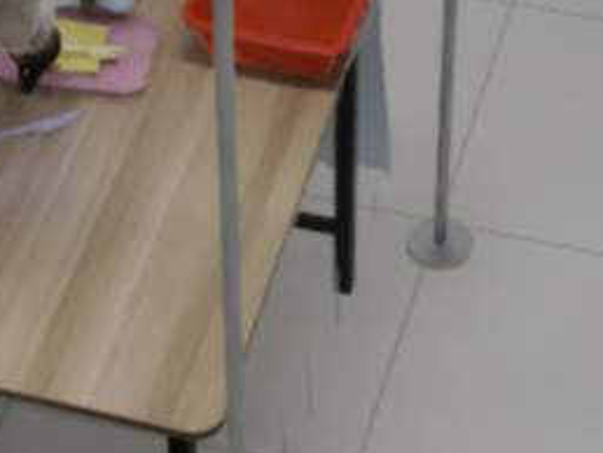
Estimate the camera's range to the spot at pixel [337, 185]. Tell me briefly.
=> Roughly 4.86m from the viewpoint.
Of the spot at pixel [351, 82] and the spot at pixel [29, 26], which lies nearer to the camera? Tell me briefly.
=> Closer: the spot at pixel [29, 26]
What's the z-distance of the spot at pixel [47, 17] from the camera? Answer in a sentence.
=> Its depth is about 4.08m.
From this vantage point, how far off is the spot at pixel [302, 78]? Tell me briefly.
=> About 4.36m from the camera.
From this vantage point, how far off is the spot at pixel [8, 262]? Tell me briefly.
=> 4.11m.
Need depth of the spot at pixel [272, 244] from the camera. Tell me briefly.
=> 4.13m.
